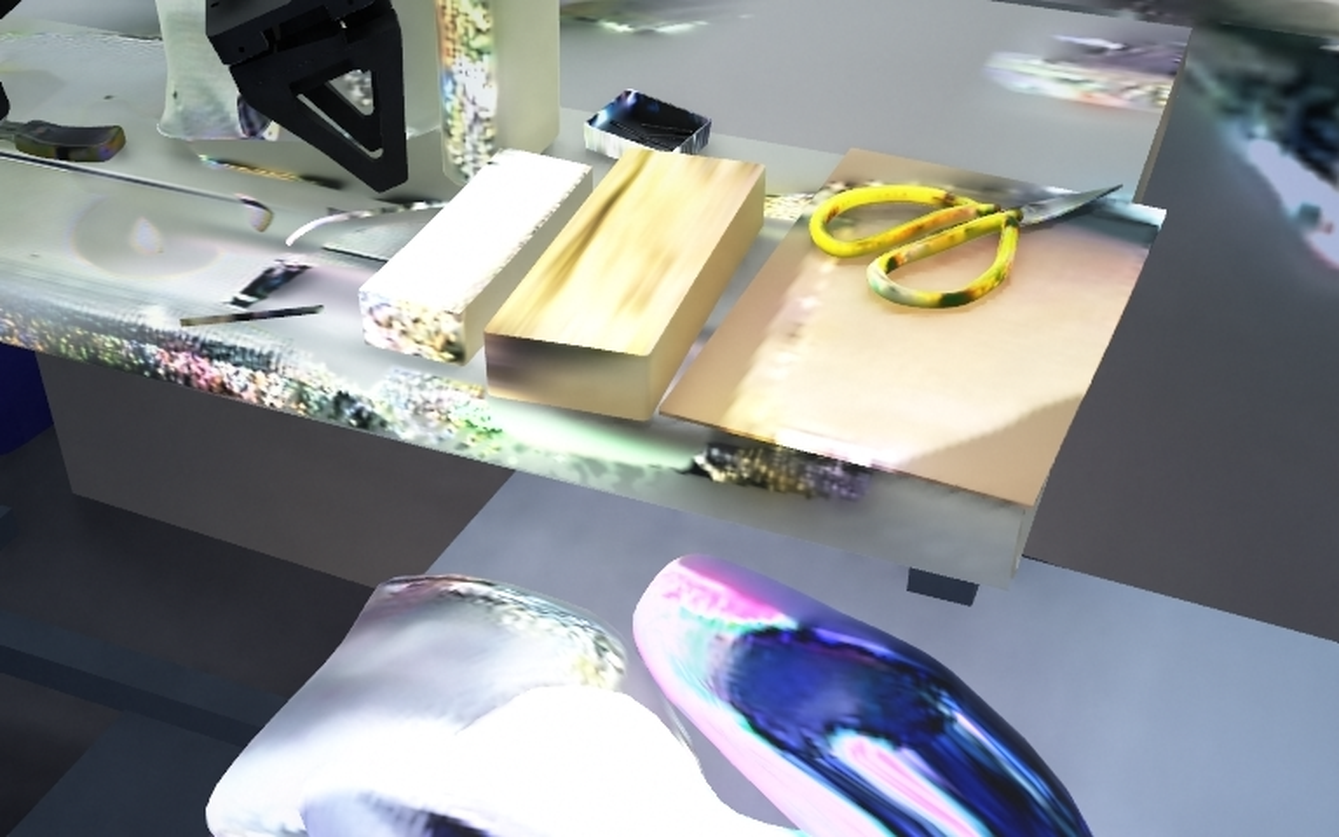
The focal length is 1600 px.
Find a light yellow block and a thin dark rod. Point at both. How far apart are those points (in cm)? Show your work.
Light yellow block: pixel (673, 251), depth ≈ 71.5 cm
Thin dark rod: pixel (300, 313), depth ≈ 73.2 cm
Offset in the image plane ≈ 17.2 cm
Depth offset = 73.2 - 71.5 = 1.7 cm
Distance = √(offset in the image plane² + depth offset²) = √(17.2² + 1.7²) = 17.3 cm
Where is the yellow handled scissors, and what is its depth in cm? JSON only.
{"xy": [877, 274], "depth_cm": 73.6}
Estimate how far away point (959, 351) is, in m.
0.70
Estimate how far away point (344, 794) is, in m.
0.65
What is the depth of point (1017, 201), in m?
0.82
